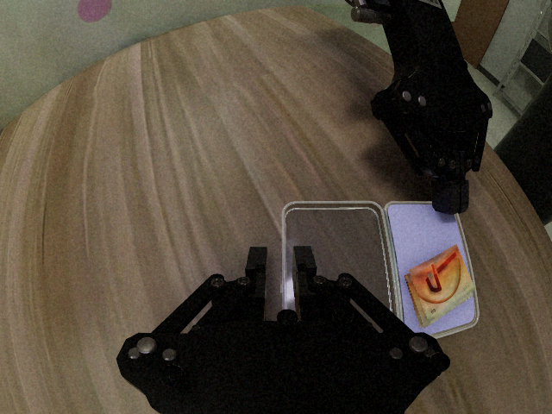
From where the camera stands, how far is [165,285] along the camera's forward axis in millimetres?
114

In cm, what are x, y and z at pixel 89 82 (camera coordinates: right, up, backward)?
(-25.3, 16.9, -22.4)

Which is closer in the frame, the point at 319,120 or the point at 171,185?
the point at 171,185

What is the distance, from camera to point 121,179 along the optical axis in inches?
5.76

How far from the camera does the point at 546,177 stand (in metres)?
0.129

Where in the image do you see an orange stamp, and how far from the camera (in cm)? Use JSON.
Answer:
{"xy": [444, 291], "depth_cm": 10.0}

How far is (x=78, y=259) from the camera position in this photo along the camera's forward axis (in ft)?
0.388

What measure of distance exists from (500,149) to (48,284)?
0.458 metres

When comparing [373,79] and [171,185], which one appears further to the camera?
[373,79]

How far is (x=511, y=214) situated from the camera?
133mm

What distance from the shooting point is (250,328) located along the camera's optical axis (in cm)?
6.2

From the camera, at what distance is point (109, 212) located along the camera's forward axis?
0.134m

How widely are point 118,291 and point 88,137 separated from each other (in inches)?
6.06

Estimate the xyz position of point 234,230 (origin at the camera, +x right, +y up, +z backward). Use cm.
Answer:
(-2.3, -1.3, -13.0)

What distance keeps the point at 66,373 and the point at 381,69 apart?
0.378m

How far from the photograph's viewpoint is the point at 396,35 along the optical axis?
103mm

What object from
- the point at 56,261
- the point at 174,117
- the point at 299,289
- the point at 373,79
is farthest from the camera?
the point at 373,79

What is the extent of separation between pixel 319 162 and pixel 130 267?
0.133 m
